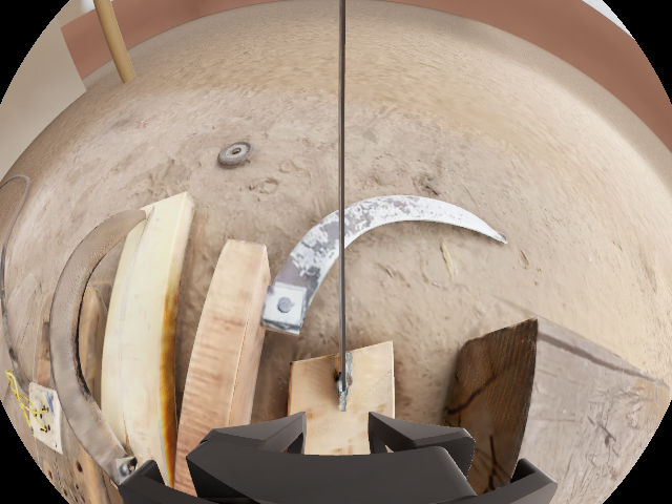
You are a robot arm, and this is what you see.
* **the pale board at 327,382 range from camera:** 6.8 inches
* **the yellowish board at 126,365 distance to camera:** 6.4 inches
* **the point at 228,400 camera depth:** 4.2 inches
